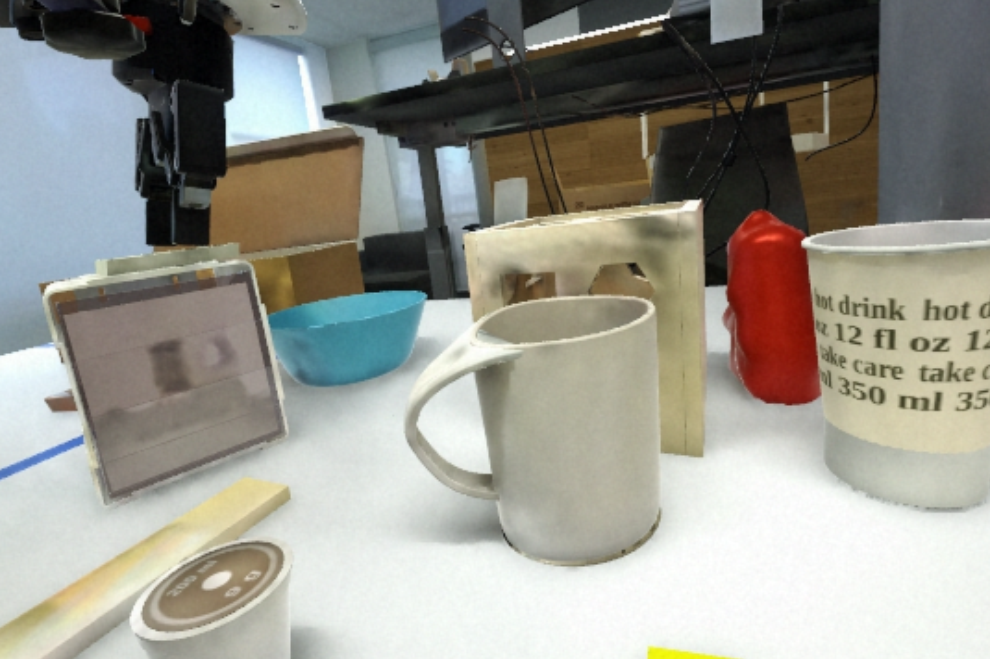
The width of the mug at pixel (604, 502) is 4.4 inches.
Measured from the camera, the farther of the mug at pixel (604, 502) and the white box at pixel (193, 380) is the white box.
